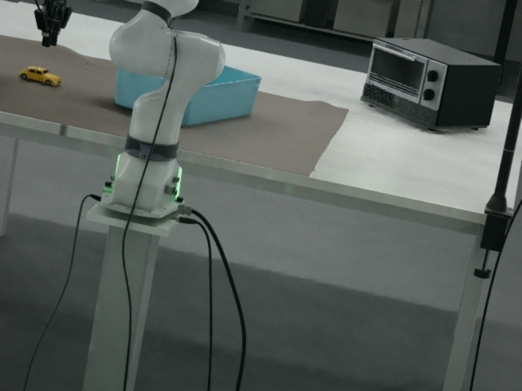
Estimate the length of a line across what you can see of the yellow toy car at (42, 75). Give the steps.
True size ≈ 10.4 cm
Edge pixels: (21, 70), (61, 80)
Size in pixels = sqrt((61 - 21)^2 + (80 - 70)^2) = 41 px
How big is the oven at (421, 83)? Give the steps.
True size ≈ 35.9 cm
Edge pixels: (367, 71), (494, 99)
Size in pixels = sqrt((494 - 367)^2 + (99 - 71)^2) = 130 px
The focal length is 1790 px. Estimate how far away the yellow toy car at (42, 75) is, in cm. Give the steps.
Depth = focal length * true size / size in pixels = 1790 * 10.4 / 41 = 454.0 cm
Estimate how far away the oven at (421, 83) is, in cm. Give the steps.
Depth = focal length * true size / size in pixels = 1790 * 35.9 / 130 = 494.3 cm
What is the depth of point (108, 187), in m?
4.027
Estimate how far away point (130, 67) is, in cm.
390.0
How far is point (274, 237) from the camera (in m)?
6.230
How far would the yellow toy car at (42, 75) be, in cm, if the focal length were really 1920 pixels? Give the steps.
Depth = focal length * true size / size in pixels = 1920 * 10.4 / 41 = 487.0 cm
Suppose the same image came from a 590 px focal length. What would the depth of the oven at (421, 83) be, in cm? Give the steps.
Depth = focal length * true size / size in pixels = 590 * 35.9 / 130 = 162.9 cm
